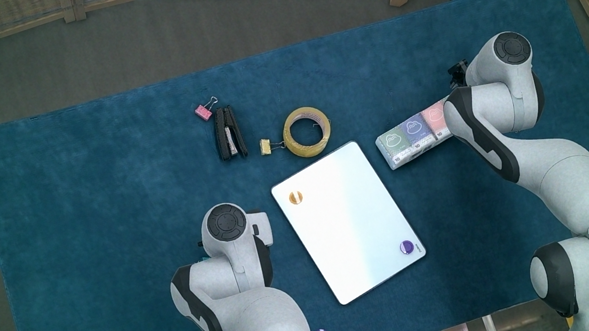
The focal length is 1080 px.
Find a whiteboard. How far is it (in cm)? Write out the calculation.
Pixel: (343, 193)
Edge pixels: (311, 163), (385, 281)
Size in the image = √((385 − 311)² + (281 − 163)²) = 139 px
Real size ≈ 30.0 cm
Depth = focal length × real size ÷ size in the image = 1080 × 30.0 ÷ 139 = 233.1 cm
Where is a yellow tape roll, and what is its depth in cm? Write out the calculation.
Pixel: (325, 124)
Edge pixels: (298, 155), (314, 108)
Size in the image = √((314 − 298)² + (155 − 108)²) = 50 px
Real size ≈ 10.7 cm
Depth = focal length × real size ÷ size in the image = 1080 × 10.7 ÷ 50 = 231.1 cm
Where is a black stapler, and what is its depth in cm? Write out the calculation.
Pixel: (222, 134)
Edge pixels: (219, 107), (235, 154)
Size in the image = √((235 − 219)² + (154 − 107)²) = 50 px
Real size ≈ 10.9 cm
Depth = focal length × real size ÷ size in the image = 1080 × 10.9 ÷ 50 = 235.4 cm
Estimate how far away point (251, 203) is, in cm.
233.3
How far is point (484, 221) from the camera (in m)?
2.369
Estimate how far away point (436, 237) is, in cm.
235.0
